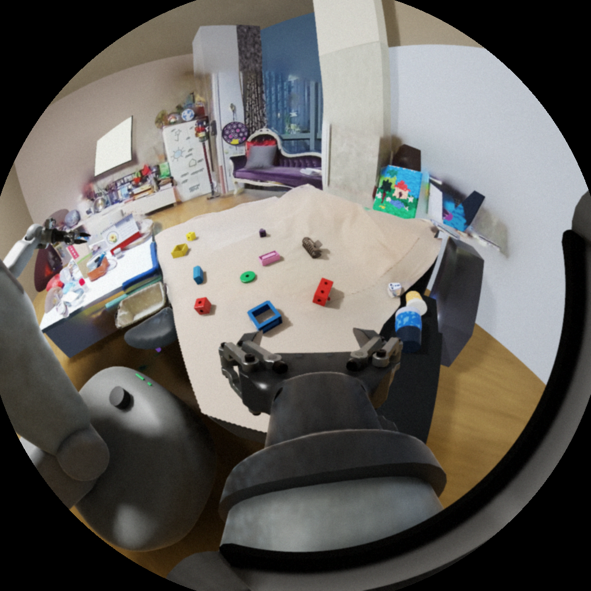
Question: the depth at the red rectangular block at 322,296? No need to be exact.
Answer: Roughly 0.54 m.

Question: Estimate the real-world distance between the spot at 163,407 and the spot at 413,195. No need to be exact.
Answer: ~1.14 m

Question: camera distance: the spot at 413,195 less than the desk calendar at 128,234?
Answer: yes

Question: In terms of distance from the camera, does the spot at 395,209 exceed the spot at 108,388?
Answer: yes

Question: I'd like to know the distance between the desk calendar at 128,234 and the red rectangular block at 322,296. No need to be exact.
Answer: It comes to 1.34 m.

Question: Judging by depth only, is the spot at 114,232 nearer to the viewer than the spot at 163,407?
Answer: no

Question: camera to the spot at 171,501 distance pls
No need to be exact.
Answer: Its depth is about 0.25 m.

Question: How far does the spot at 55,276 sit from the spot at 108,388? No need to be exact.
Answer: Best guess: 1.06 m.

